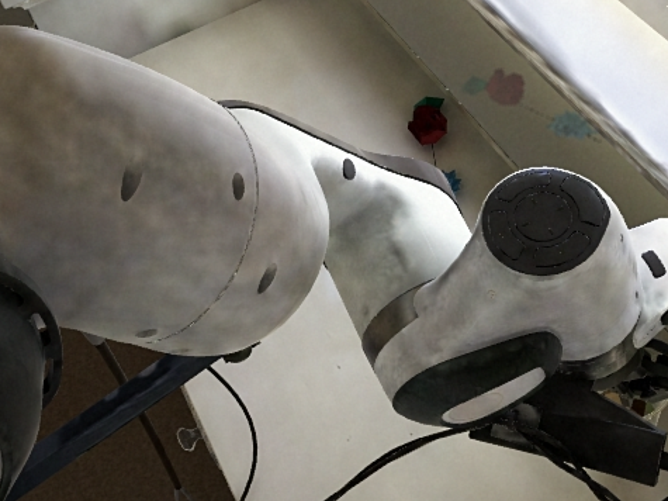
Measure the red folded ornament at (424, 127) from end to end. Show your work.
Actual span ~ 4.6 cm
Edges: (414, 138), (440, 111)
Span in pixels = sqrt((440 - 414)**2 + (138 - 111)**2) = 37 px
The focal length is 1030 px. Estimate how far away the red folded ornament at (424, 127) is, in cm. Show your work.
Distance = focal length * actual span / span in pixels = 1030 * 4.6 / 37 = 128.1 cm
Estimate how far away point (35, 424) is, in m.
0.329
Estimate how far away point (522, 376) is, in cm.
61.9
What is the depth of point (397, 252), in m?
0.629
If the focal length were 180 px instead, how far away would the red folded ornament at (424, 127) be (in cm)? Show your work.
Distance = focal length * actual span / span in pixels = 180 * 4.6 / 37 = 22.4 cm
